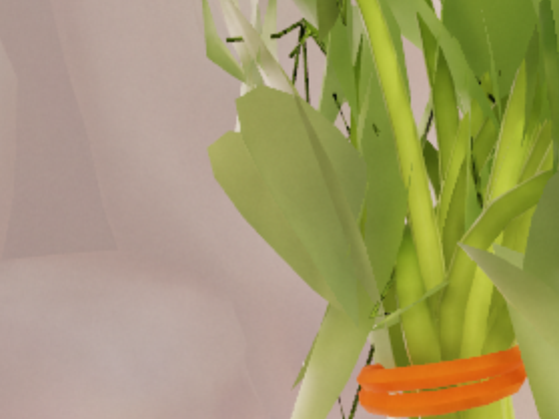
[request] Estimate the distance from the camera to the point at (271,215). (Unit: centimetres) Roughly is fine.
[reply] about 9 cm
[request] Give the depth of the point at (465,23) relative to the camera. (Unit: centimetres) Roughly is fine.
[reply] about 9 cm
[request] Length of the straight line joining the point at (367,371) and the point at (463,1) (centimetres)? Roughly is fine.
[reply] about 7 cm
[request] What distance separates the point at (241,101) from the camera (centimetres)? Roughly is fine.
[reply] about 8 cm
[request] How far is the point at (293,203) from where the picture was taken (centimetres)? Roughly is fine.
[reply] about 8 cm
